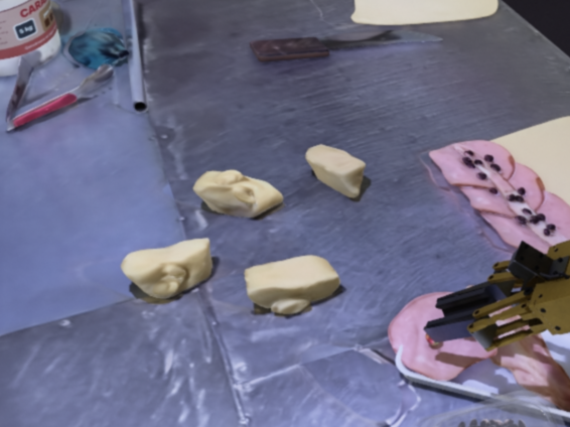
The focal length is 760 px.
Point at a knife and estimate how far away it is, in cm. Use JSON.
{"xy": [360, 39], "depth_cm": 139.5}
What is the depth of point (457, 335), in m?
0.774
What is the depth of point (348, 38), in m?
1.401
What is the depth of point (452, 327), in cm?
76.9
